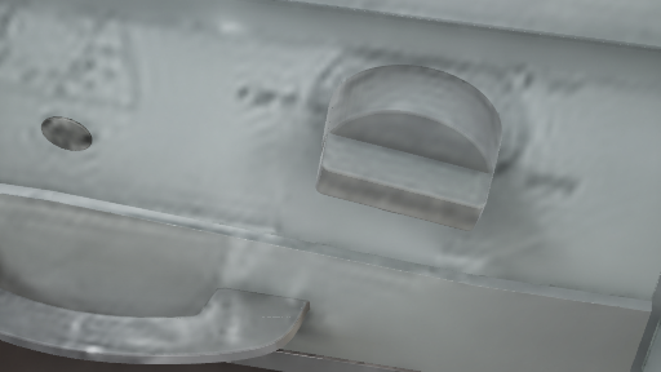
Depth of the spot at (393,203) from the viewer? Tell me briefly.
Close to 287 mm.

How far does the camera sit from the oven knob at (406,132)? Tell me briefly.
281 mm.

I'm wondering how far the spot at (442,318) is from the oven knob at (406,132). Tell me briefly.
Close to 98 mm.

